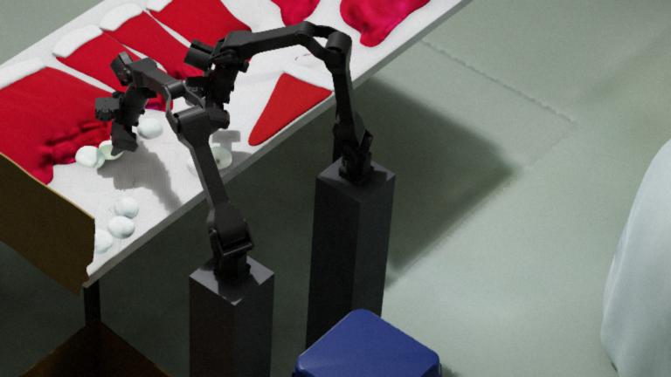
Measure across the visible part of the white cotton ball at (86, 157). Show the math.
Actual size ≈ 7.2 cm
Opposite edges: (75, 157), (104, 157)
Apparent size = 104 - 75 = 29 px
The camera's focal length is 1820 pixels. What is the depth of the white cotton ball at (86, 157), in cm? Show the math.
Depth = focal length * actual size / apparent size = 1820 * 7.2 / 29 = 451.9 cm
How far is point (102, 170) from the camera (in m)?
4.445
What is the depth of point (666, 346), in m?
4.589
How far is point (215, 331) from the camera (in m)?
4.251
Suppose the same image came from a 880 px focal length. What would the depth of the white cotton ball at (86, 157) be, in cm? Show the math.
Depth = focal length * actual size / apparent size = 880 * 7.2 / 29 = 218.5 cm
